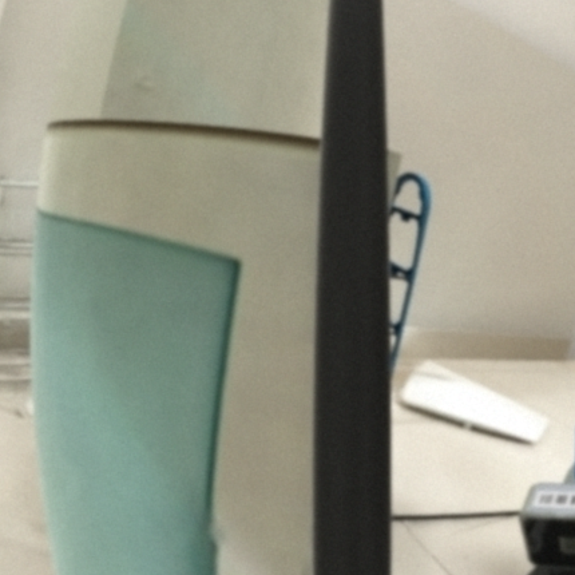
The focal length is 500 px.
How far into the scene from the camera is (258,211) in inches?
7.46

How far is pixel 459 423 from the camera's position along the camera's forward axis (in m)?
1.153

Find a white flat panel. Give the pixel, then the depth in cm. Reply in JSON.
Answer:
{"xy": [443, 392], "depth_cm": 133.3}

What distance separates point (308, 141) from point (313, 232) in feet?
0.110

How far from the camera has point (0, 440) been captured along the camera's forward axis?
78.7cm

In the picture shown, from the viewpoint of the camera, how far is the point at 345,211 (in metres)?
0.068

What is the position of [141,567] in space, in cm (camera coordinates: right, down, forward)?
(-9.0, 15.6, 24.9)

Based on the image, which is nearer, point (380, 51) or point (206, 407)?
point (380, 51)

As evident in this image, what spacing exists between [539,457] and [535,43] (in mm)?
1424

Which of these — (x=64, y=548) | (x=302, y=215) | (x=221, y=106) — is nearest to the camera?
(x=302, y=215)

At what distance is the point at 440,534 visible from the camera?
724mm

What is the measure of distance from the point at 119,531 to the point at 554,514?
0.231 m

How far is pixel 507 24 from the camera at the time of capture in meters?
1.461

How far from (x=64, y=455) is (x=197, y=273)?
6.03 inches

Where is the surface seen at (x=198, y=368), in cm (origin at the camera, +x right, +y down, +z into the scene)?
(-3.8, 3.4, 21.0)

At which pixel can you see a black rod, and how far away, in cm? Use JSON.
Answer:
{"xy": [340, 333], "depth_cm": 6.3}

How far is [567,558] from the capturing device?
0.192 metres

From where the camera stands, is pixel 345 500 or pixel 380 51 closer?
pixel 345 500

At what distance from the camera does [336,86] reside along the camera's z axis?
76 millimetres
